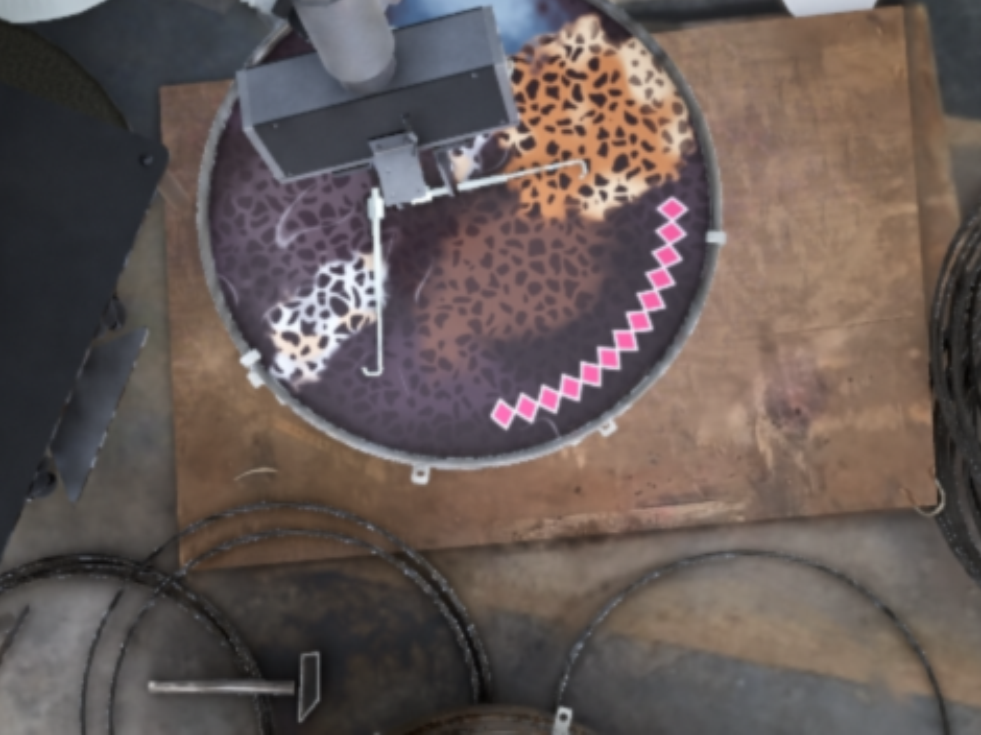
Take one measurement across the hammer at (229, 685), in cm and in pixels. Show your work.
True size ≈ 15.8 cm
Opposite edges: (148, 685), (294, 685)
Size in the image = 294 − 148 = 146 px
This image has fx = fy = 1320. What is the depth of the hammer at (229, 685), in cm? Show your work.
Depth = focal length × true size ÷ size in the image = 1320 × 15.8 ÷ 146 = 142.8 cm
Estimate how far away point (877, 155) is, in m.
1.48
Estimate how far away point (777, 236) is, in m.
1.48
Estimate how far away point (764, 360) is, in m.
1.46
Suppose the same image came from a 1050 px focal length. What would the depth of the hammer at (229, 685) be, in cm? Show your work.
Depth = focal length × true size ÷ size in the image = 1050 × 15.8 ÷ 146 = 113.6 cm
